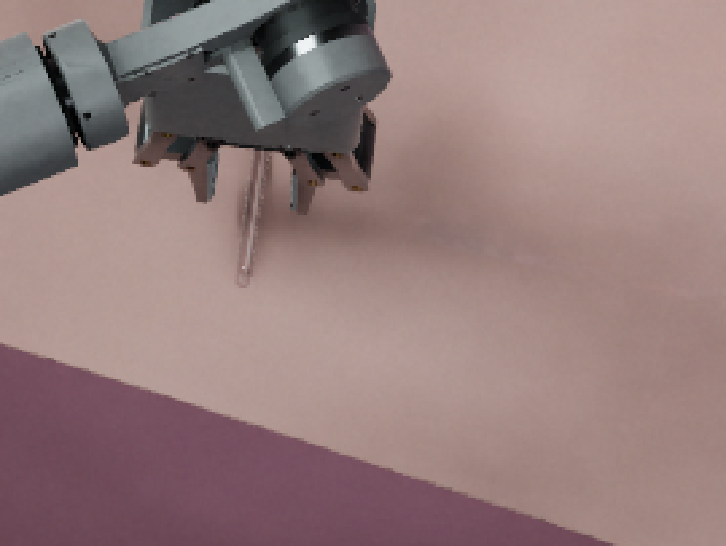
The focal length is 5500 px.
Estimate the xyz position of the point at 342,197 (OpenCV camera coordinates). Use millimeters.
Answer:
(-9, -35, 2551)

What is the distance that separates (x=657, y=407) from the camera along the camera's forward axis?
2525mm

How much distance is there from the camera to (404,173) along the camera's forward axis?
2556 mm

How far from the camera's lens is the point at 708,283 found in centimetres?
254.3

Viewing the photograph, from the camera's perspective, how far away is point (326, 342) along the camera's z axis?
2.53 meters

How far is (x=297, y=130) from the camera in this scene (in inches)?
93.33

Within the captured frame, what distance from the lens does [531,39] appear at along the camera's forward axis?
2.58 metres

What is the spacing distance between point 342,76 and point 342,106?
0.104 feet

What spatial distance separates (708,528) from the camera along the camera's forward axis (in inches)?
98.76

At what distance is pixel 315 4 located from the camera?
216.1 cm

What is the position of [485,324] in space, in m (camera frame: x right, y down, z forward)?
(0.056, 0.023, 2.535)

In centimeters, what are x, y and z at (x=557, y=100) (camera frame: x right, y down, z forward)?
(9.1, -8.0, 256.8)

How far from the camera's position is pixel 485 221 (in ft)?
8.36
